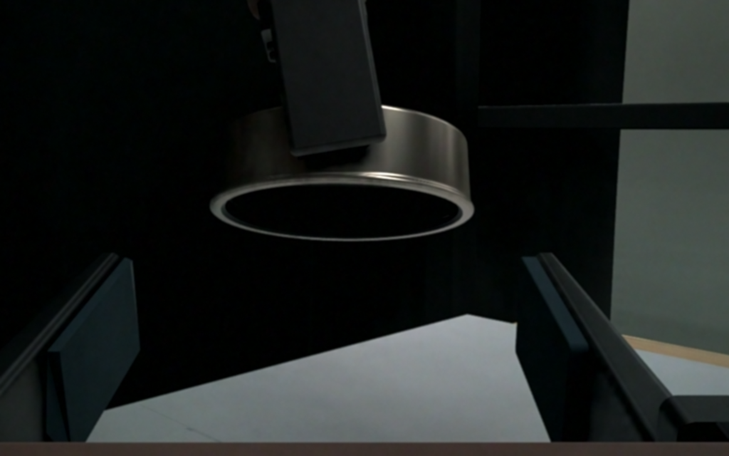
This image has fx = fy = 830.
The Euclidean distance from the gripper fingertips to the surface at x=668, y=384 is thirty-eight centimetres.
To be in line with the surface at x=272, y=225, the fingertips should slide two centimetres to the left.
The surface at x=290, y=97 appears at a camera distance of nineteen centimetres.
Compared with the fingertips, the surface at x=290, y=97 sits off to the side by one centimetre to the left.
